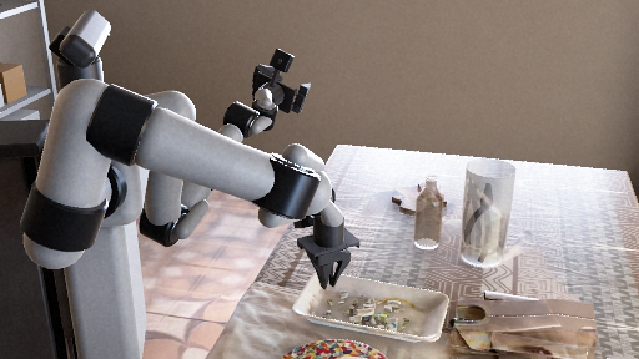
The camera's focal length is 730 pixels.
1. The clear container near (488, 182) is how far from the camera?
1.45 m
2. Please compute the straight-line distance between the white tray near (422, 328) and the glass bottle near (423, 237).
0.30 m
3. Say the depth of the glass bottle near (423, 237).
1.59 m
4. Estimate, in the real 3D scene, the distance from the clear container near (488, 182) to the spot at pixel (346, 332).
0.41 m
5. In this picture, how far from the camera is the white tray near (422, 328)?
1.33 m
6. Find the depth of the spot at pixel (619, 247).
1.62 m
